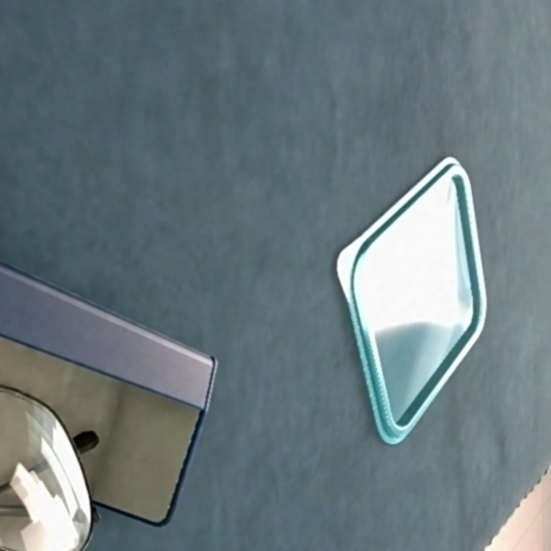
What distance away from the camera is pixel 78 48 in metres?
0.264

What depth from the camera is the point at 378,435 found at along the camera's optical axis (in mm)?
426

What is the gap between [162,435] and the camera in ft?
0.855

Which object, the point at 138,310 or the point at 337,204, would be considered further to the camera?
the point at 337,204

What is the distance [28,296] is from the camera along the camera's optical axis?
0.204m

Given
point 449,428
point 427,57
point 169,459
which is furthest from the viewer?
point 449,428

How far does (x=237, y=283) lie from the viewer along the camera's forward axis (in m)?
0.328

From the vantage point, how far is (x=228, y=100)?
0.321 m

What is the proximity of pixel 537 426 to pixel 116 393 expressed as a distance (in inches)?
17.58

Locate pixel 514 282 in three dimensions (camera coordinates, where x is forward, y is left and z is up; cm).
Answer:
(57.8, -16.4, -0.5)

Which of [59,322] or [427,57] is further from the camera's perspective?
[427,57]

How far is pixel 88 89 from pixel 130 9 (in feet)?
0.108

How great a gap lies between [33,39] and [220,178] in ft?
0.290

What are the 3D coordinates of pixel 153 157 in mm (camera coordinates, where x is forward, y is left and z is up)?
(290, 40, 39)

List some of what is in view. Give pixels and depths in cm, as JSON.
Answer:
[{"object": "eyeglasses", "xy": [7, 492], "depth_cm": 21.6}]

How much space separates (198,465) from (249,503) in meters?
0.039

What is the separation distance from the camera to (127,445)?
0.267m

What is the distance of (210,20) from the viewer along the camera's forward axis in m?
0.312
